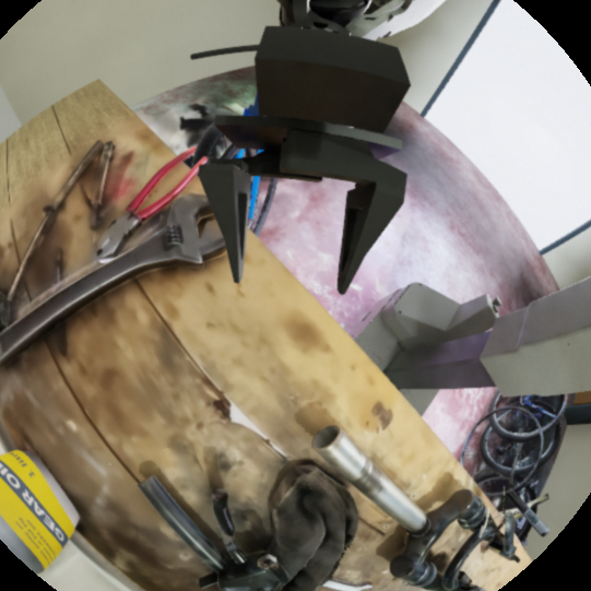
**So how far is the red handled pliers at (116, 240) from the short metal bar at (99, 182)? Reply in plain English.**
Straight-line distance, the red handled pliers at (116, 240) to the short metal bar at (99, 182): 11.6 centimeters.

**Pick the farther one: the long screwdriver at (98, 143) or the surface at (533, 323). Answer in a sentence.**
Between the long screwdriver at (98, 143) and the surface at (533, 323), the more distant from the lens is the surface at (533, 323).

**What distance separates the dark bicycle component at (231, 576) from the camera? Answer in a sentence.**
The distance between the lens and the dark bicycle component at (231, 576) is 13.2 centimeters.

**what's the real distance the long screwdriver at (98, 143) to the surface at (344, 117)
Reply in plain English.**
Straight-line distance, the long screwdriver at (98, 143) to the surface at (344, 117): 42.5 centimeters.

